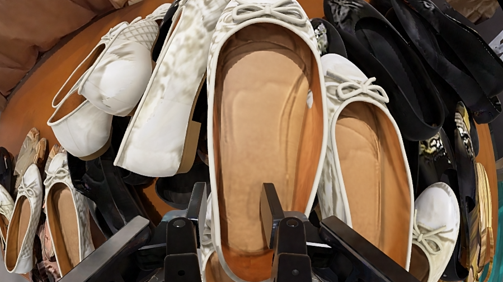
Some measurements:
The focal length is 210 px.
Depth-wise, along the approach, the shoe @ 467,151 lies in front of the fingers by 3cm.
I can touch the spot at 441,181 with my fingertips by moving 30cm right, 3cm down and 5cm forward.
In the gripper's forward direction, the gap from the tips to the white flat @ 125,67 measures 5cm.
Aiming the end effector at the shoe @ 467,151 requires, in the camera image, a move up.
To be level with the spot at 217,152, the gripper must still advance 3cm.
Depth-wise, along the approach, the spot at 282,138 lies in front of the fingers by 4cm.
